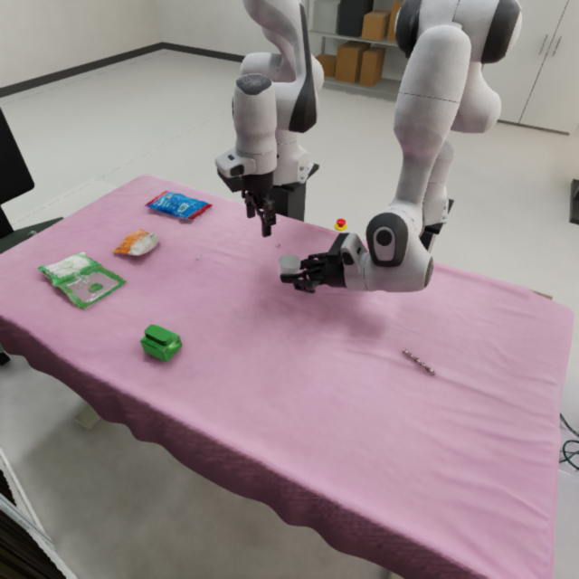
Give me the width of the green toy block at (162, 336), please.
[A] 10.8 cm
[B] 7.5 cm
B
